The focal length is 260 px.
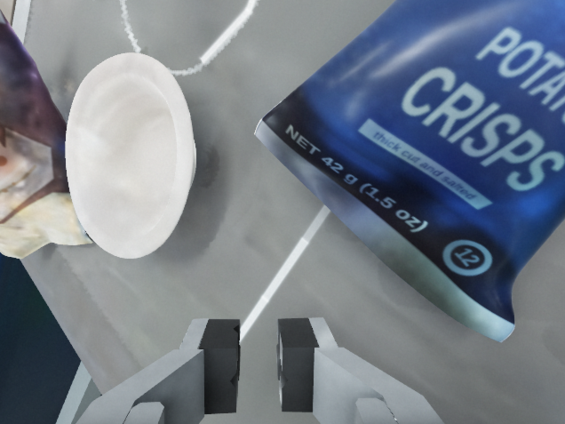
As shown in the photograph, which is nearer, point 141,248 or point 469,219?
point 469,219

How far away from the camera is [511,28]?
0.227ft

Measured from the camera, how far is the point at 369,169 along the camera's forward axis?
103mm

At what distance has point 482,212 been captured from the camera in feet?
0.309

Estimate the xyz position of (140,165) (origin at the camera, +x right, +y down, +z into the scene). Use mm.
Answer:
(-136, -45, 237)

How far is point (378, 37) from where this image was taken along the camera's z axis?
0.081m

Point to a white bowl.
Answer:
(114, 200)

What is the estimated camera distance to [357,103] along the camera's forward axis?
0.086 m

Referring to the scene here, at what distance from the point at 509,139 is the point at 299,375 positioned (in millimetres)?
87

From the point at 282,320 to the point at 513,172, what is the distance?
8.3 cm

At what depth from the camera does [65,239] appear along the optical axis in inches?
11.21

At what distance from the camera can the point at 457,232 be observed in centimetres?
10.3

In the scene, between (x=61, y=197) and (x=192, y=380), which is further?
(x=61, y=197)

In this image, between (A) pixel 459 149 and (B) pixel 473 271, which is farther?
(B) pixel 473 271

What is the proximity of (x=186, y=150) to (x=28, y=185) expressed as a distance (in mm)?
215

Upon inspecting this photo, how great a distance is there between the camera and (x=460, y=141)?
0.082 metres

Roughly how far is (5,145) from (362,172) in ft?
1.042

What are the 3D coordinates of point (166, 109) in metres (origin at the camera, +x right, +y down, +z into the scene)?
(-0.098, -0.086, 0.208)
